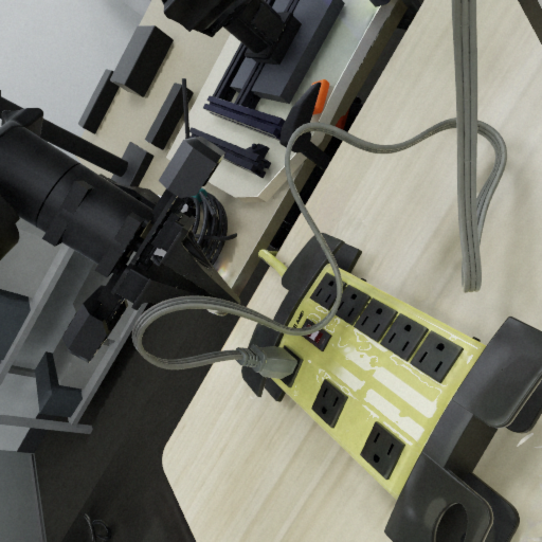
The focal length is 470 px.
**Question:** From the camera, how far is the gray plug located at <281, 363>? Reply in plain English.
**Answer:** 15.2 in or so.

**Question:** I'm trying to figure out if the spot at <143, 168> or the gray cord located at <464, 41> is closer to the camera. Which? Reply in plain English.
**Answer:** The gray cord located at <464, 41> is the nearer one.

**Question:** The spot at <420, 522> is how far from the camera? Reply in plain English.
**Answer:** I'd estimate 11.5 in.

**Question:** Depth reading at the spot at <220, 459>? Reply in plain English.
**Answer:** About 19.2 in.

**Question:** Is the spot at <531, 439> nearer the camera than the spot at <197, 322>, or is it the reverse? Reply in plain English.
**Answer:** The spot at <531, 439> is nearer.

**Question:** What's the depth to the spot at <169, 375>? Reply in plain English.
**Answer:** Estimated at 81.3 in.

